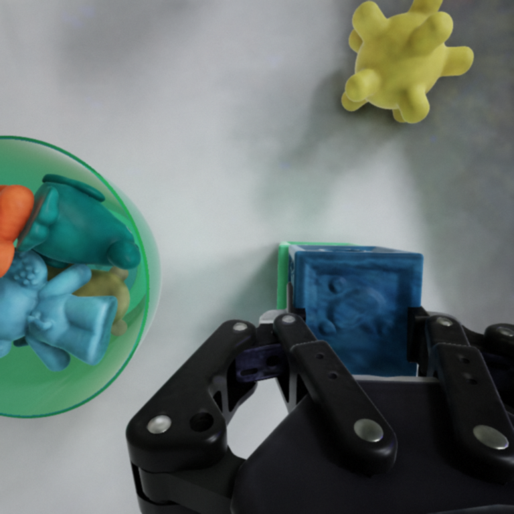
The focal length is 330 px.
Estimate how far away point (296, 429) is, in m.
0.079
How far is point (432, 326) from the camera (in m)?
0.117
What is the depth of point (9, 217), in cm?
17.4
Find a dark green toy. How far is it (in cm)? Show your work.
Location: (88, 223)
Edge pixels: (73, 263), (101, 192)
Apparent size = √((101 - 73)² + (263 - 192)²) = 76 px
Real size ≈ 4.7 cm
Depth = focal length × real size / apparent size = 330 × 4.7 / 76 = 20.4 cm
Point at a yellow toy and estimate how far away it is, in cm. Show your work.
Location: (391, 73)
Edge pixels: (357, 53), (470, 67)
Apparent size = √((470 - 357)² + (67 - 53)²) = 114 px
Real size ≈ 6.4 cm
Depth = focal length × real size / apparent size = 330 × 6.4 / 114 = 18.5 cm
